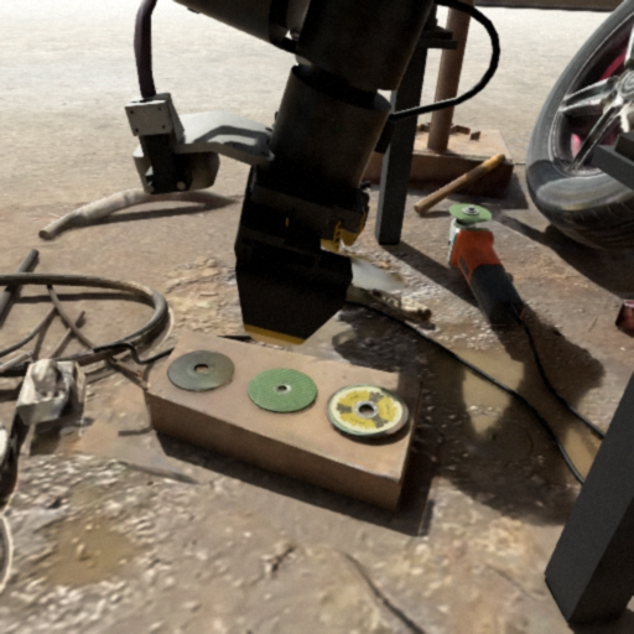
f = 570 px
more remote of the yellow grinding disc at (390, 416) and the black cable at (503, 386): the black cable
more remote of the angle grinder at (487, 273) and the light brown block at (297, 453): the angle grinder
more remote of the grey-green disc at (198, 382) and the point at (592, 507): the grey-green disc at (198, 382)
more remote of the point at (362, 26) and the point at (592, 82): the point at (592, 82)
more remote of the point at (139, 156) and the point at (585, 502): the point at (585, 502)
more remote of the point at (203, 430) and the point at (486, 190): the point at (486, 190)
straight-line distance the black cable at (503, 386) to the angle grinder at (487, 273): 233 millimeters
